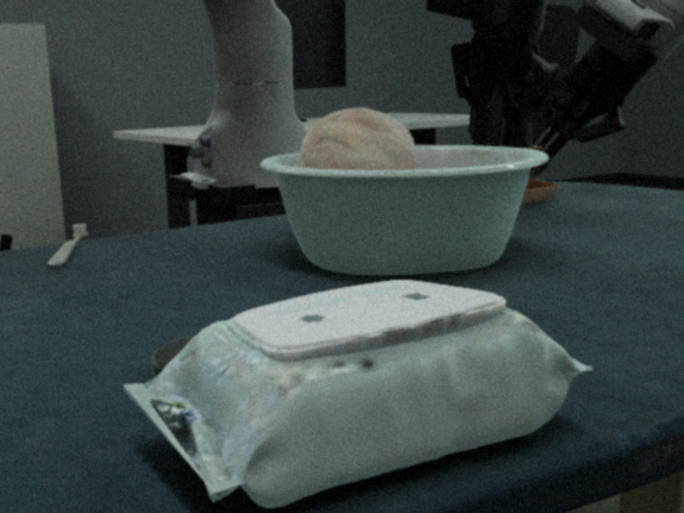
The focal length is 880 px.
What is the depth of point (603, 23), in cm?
103.6
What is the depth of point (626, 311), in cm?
63.0
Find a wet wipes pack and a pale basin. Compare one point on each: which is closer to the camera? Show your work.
Wet wipes pack: at (428, 373), depth: about 36.9 cm
Pale basin: at (476, 216), depth: about 73.4 cm
Depths: 36.9 < 73.4
Answer: wet wipes pack
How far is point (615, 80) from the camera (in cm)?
108.0
